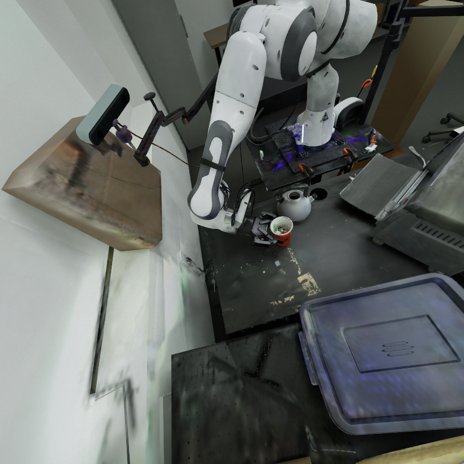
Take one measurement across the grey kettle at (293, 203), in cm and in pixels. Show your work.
Physical size ≈ 14.4 cm
Opposite edges: (277, 207), (314, 199)
Size in pixels = √((314 - 277)² + (207 - 199)²) = 38 px
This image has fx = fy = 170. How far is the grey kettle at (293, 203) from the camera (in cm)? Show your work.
Depth = focal length · physical size / size in pixels = 170 · 14.4 / 38 = 64.4 cm
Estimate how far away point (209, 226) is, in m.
0.640
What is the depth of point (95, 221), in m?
0.605
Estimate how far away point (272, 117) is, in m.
1.089
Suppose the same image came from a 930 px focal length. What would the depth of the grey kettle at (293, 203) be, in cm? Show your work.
Depth = focal length · physical size / size in pixels = 930 · 14.4 / 38 = 352.4 cm
